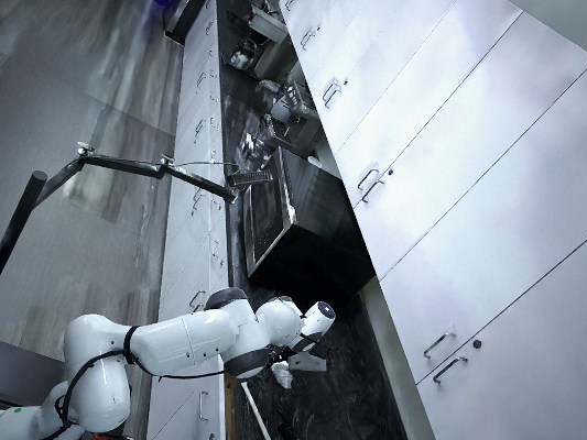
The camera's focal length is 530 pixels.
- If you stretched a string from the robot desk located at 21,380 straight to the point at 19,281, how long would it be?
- 1.34 m
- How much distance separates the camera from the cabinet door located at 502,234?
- 1.43 m
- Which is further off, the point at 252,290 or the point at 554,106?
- The point at 252,290
